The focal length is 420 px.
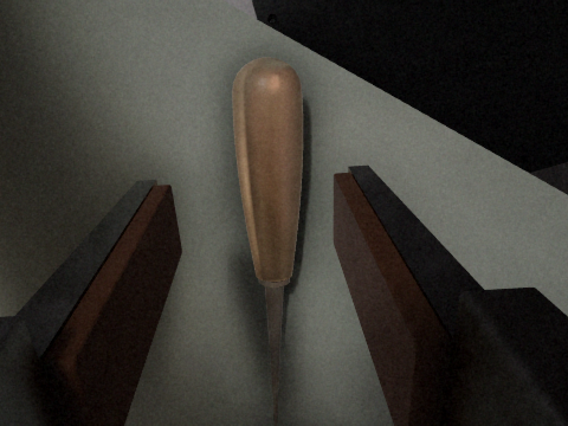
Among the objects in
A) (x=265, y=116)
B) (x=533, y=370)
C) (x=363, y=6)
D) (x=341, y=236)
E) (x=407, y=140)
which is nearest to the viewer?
(x=533, y=370)

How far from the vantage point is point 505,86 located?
57.1 cm

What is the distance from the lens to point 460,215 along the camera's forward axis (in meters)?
0.130

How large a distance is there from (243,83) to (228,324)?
0.240ft

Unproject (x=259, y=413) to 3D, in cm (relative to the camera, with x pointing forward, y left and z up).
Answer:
(13.7, 0.8, -6.5)

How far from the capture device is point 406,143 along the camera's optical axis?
12.6cm

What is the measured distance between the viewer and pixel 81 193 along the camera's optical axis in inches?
4.90

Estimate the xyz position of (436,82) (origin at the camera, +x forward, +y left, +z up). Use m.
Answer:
(0.566, -0.197, 0.171)

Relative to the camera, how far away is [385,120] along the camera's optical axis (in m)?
0.125

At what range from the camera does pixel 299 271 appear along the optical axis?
0.131 metres

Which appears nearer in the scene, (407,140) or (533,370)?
(533,370)

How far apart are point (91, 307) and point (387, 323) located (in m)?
0.032

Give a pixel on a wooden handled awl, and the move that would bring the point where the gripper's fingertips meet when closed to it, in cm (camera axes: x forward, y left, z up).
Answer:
(275, 141), offset (2.4, -0.3, 1.8)

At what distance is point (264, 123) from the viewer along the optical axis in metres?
0.105

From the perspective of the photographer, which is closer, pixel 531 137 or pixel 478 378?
pixel 478 378

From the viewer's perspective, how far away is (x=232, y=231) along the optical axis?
0.420 ft
